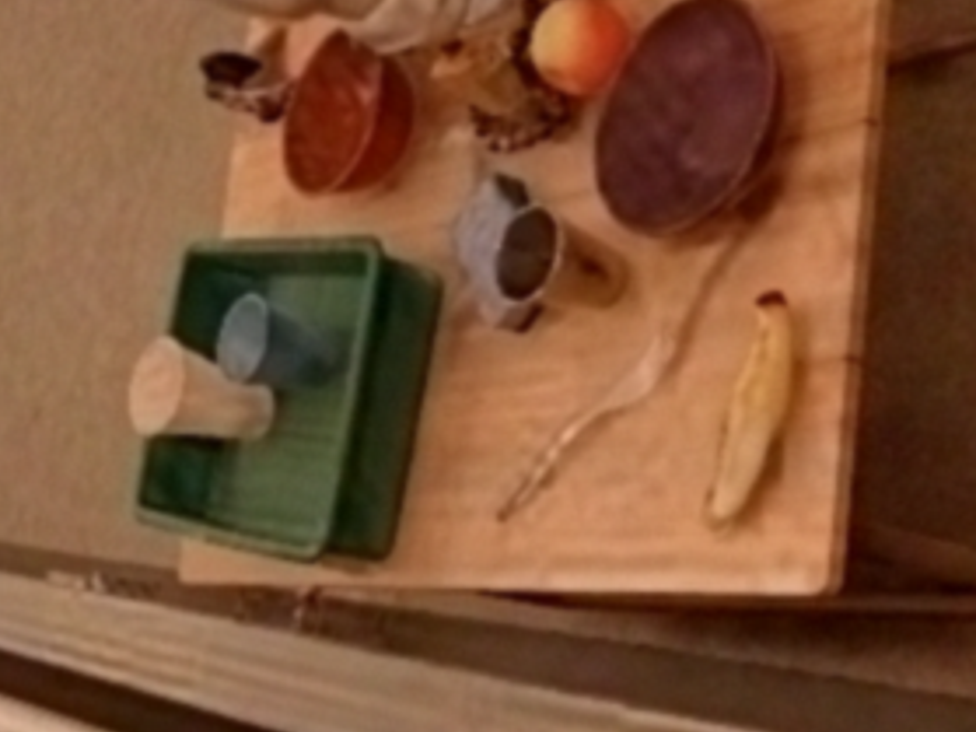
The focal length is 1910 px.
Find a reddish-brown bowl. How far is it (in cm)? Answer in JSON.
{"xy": [330, 145], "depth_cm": 167.6}
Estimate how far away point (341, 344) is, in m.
1.632
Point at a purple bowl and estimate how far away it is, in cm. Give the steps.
Position in the image: (666, 113)
Endpoints: (634, 234), (749, 4)
Apparent span = √((749 - 634)² + (234 - 4)²) = 257 px
True span ≈ 16.4 cm
Distance from the camera = focal length × true span / apparent span = 1910 × 16.4 / 257 = 121.9 cm
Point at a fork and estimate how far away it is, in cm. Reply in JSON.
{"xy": [648, 366], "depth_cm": 129.8}
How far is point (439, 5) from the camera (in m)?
1.259
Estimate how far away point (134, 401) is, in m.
1.704
